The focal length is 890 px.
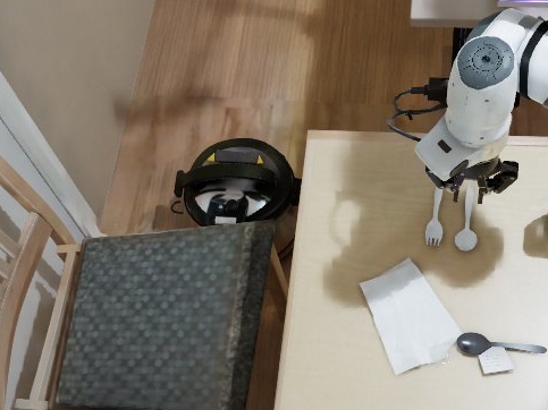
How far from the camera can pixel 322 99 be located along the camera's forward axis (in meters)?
2.572

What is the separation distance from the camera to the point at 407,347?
4.553 ft

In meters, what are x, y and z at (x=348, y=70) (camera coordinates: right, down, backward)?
(0.220, -0.394, -2.608)

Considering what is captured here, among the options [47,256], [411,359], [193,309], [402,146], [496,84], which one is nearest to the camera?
[496,84]

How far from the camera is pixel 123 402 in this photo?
67.27 inches

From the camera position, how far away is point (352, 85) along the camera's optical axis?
2581mm

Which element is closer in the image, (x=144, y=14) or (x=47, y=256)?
(x=47, y=256)

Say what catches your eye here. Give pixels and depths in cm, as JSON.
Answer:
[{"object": "white paper napkin", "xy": [414, 302], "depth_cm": 142.2}, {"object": "wooden chair", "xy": [50, 364], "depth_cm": 183.3}, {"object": "small white paper", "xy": [496, 358], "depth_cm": 135.5}]

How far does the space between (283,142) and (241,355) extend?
92.9 centimetres

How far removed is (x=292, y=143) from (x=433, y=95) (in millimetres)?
1233

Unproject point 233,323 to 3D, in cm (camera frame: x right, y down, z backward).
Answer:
(-8.0, 23.4, -175.6)

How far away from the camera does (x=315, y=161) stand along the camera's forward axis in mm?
1578

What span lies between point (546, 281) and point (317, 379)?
15.65 inches

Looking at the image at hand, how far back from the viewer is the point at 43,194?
2.102 m

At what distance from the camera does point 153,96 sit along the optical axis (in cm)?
265.8

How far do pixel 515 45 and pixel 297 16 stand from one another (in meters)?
1.673

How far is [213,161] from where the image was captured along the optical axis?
2231 millimetres

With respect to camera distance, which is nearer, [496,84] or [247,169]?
[496,84]
